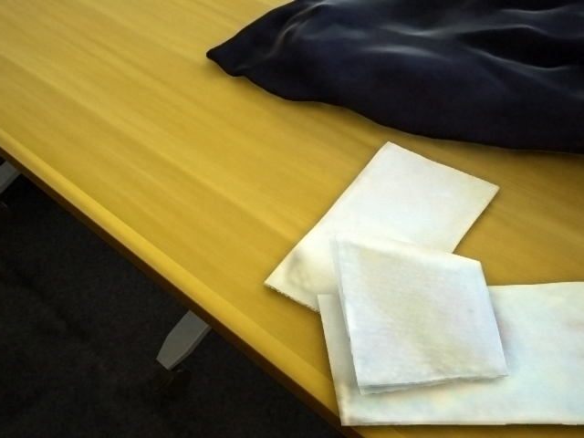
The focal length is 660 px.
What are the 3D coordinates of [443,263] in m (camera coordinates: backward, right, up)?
(-0.504, 0.114, -0.033)

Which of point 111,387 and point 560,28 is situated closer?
point 560,28

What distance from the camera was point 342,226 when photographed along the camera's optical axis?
22.80 inches

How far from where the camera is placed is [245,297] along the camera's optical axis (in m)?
0.551

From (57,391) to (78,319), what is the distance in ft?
0.575

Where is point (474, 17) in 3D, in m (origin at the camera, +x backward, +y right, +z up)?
(-0.699, 0.191, 0.210)

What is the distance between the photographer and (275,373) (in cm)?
51.9

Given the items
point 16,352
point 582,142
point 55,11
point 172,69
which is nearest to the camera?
point 582,142

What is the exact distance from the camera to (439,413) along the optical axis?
1.490 ft

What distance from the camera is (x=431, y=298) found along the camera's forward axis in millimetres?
489

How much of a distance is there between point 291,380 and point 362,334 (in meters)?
0.070

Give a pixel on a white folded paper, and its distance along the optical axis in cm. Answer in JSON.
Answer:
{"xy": [395, 337], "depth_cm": 47.1}

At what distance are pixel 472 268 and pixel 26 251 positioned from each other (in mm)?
1390

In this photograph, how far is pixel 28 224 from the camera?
1704mm

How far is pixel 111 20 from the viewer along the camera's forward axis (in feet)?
2.919

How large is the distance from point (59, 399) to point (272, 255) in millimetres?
956

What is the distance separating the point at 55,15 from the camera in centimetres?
92.0
